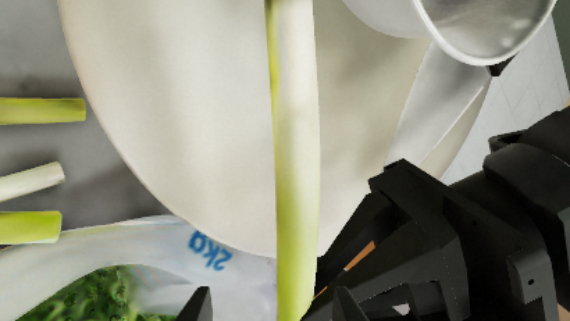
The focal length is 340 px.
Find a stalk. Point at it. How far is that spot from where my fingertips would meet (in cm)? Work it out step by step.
Where the fingertips would meet: at (272, 300), depth ≈ 10.1 cm
Stalk: at (289, 56), depth ≈ 12.4 cm
Forward = object depth − fingertip depth = 12.4 − 10.1 = 2.3 cm
Right of the fingertips ≈ 0.6 cm
Down from the fingertips ≈ -7.7 cm
Straight-line distance = √(forward² + right² + down²) = √(2.3² + 0.6² + (-7.7)²) = 8.1 cm
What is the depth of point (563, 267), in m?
0.149
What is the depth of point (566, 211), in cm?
14.0
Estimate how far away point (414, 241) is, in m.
0.148
